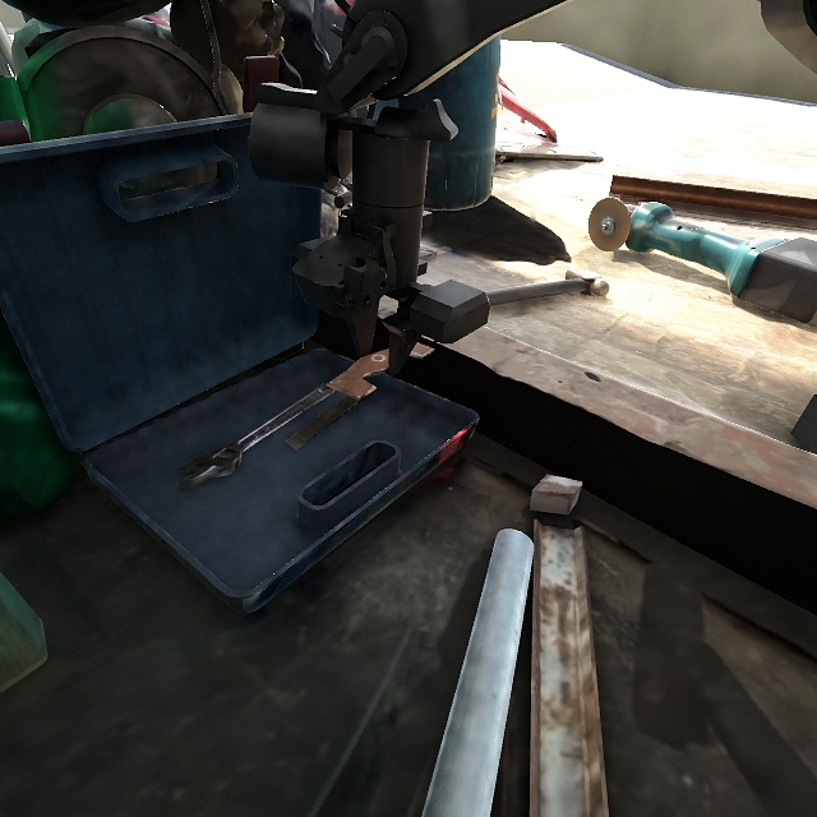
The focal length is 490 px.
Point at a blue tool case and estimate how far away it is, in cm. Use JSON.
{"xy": [130, 351], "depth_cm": 46.5}
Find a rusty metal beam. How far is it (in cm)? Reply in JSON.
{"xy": [558, 647], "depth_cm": 34.7}
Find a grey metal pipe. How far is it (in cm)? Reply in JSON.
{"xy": [479, 724], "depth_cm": 26.6}
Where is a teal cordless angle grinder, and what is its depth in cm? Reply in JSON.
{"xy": [760, 268], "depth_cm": 69.5}
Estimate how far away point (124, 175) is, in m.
0.36
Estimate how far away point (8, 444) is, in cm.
39.8
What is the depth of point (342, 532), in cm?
39.1
